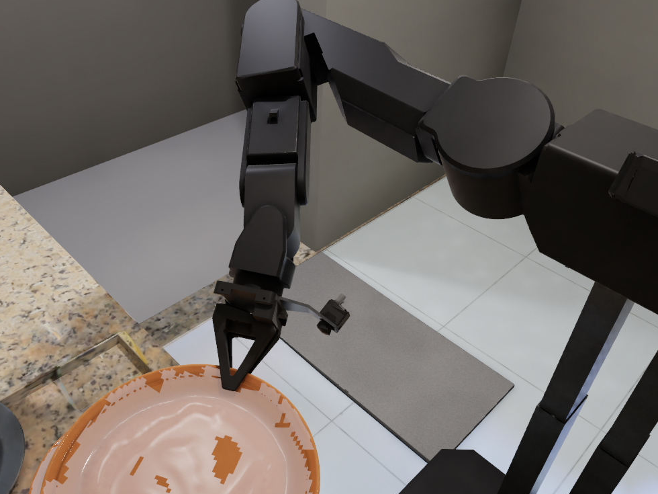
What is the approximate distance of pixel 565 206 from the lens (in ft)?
1.842

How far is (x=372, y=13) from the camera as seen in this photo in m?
2.118

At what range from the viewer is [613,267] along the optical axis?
0.554 metres

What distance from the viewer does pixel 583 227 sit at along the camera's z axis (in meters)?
0.558

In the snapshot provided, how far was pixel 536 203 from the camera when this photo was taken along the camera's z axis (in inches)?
22.94

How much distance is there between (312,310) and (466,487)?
110.6 centimetres

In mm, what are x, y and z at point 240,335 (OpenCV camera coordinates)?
(-97, 97, 646)

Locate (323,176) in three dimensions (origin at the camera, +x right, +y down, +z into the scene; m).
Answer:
(-0.024, -0.284, 2.375)

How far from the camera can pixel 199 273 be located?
2460 millimetres

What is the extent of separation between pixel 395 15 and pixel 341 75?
1.647 meters

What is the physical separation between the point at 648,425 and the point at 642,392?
52 millimetres

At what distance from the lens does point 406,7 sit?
2.245 meters

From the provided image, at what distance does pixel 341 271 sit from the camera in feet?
8.213

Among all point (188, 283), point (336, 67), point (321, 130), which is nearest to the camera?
point (336, 67)

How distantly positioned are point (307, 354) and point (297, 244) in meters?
1.506

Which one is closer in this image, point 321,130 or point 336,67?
point 336,67

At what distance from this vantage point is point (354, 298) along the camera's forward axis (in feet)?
7.812

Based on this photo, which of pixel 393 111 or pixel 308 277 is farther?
pixel 308 277

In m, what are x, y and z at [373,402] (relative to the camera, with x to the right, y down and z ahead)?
(0.150, 0.525, 1.993)

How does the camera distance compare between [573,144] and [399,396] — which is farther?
[399,396]

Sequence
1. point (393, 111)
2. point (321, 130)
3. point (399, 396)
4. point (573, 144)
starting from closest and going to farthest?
1. point (573, 144)
2. point (393, 111)
3. point (399, 396)
4. point (321, 130)

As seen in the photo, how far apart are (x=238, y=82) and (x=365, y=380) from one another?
150.7cm

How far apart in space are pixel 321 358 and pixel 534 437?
1.267 m
